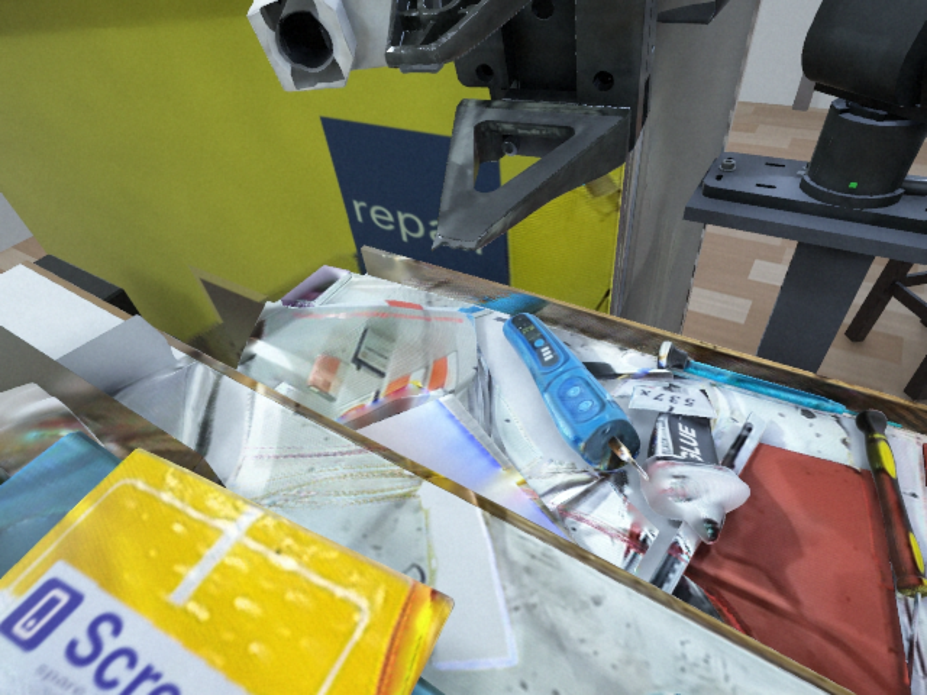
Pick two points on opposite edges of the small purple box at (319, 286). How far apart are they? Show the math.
True span ≈ 5.0 cm
Edge pixels: (294, 306), (342, 269)
Apparent span = sqrt((342 - 294)^2 + (306 - 269)^2) = 61 px
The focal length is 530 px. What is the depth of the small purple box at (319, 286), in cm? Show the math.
Distance = focal length * true span / apparent span = 530 * 5.0 / 61 = 43.4 cm
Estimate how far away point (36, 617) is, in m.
0.104
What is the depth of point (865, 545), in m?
0.236
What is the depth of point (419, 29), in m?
0.121
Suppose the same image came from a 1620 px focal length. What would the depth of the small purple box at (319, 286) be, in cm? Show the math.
Distance = focal length * true span / apparent span = 1620 * 5.0 / 61 = 132.8 cm
